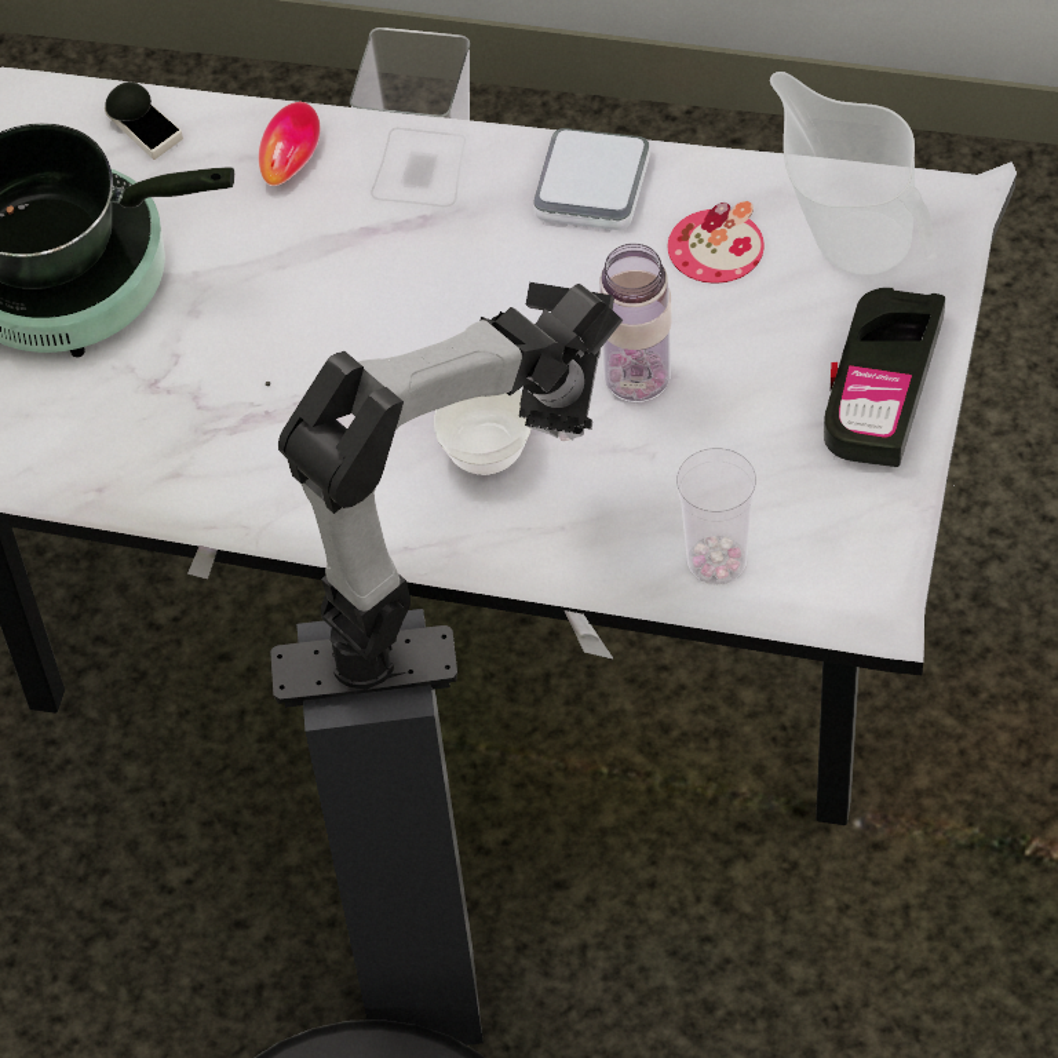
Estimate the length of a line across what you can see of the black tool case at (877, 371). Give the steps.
Physical size ≈ 9.8 cm
Opposite edges: (840, 361), (922, 385)
Size in pixels = sqrt((922 - 840)^2 + (385 - 361)^2) = 85 px
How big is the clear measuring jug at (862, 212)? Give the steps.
Physical size ≈ 20.7 cm
Opposite edges: (838, 100), (875, 273)
Size in pixels = sqrt((875 - 838)^2 + (273 - 100)^2) = 177 px
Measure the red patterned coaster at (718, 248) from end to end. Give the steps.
Physical size ≈ 11.4 cm
Opposite edges: (671, 259), (760, 231)
Size in pixels = sqrt((760 - 671)^2 + (259 - 231)^2) = 93 px
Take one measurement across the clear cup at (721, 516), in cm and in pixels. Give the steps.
Physical size ≈ 7.3 cm
Opposite edges: (682, 516), (750, 516)
Size in pixels = 750 - 682 = 68 px
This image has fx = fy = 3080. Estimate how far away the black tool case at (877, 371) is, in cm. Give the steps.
Depth = focal length * physical size / size in pixels = 3080 * 9.8 / 85 = 355.1 cm
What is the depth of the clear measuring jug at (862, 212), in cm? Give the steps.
Depth = focal length * physical size / size in pixels = 3080 * 20.7 / 177 = 360.2 cm
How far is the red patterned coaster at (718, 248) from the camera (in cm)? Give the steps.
Depth = focal length * physical size / size in pixels = 3080 * 11.4 / 93 = 377.5 cm
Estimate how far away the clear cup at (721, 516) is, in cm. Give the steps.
Depth = focal length * physical size / size in pixels = 3080 * 7.3 / 68 = 330.6 cm
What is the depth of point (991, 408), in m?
4.51
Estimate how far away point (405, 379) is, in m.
3.02
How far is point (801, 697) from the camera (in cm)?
423.7
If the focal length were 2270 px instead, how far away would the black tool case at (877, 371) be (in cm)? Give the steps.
Depth = focal length * physical size / size in pixels = 2270 * 9.8 / 85 = 261.7 cm
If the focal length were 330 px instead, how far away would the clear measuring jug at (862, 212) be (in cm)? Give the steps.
Depth = focal length * physical size / size in pixels = 330 * 20.7 / 177 = 38.6 cm
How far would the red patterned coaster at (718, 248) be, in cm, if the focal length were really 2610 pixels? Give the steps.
Depth = focal length * physical size / size in pixels = 2610 * 11.4 / 93 = 319.9 cm
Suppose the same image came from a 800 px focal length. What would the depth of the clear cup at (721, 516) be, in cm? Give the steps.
Depth = focal length * physical size / size in pixels = 800 * 7.3 / 68 = 85.9 cm
